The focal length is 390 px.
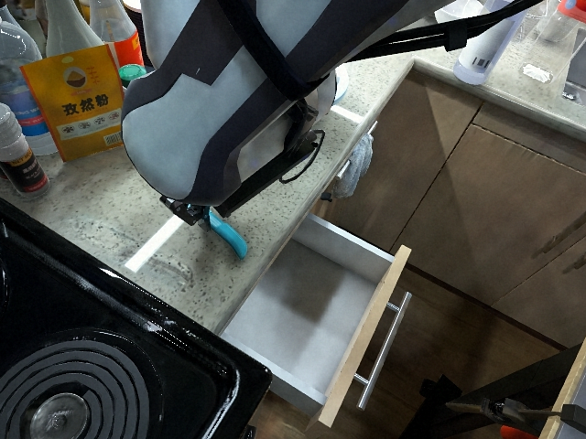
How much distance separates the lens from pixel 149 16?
308 mm

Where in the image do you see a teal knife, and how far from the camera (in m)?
(228, 233), 0.569 m

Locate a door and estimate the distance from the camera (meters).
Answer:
[499, 198], 1.095 meters

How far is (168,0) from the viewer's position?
28.9 centimetres

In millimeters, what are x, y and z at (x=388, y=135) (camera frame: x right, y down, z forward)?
(278, -243, 1142)

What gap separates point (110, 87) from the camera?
0.580 metres

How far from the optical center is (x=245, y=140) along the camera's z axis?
21.8 centimetres

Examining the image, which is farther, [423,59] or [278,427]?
[278,427]

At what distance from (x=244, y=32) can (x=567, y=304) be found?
1.436 metres

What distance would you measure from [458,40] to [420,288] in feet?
4.812

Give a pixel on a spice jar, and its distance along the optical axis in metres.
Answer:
[21,174], 0.537 metres

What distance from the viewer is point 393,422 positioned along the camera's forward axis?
4.094 ft

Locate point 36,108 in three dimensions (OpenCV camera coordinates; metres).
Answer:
(-0.366, -0.158, 0.563)

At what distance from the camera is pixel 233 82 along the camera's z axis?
18.8 centimetres

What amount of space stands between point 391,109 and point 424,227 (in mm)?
447

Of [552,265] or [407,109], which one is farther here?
[552,265]

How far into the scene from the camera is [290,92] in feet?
0.578

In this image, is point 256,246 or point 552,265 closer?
point 256,246

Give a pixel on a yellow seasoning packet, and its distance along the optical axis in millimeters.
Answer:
(94, 108), 586 millimeters

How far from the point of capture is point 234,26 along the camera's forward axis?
16.7 cm

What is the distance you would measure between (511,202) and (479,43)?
1.546 feet
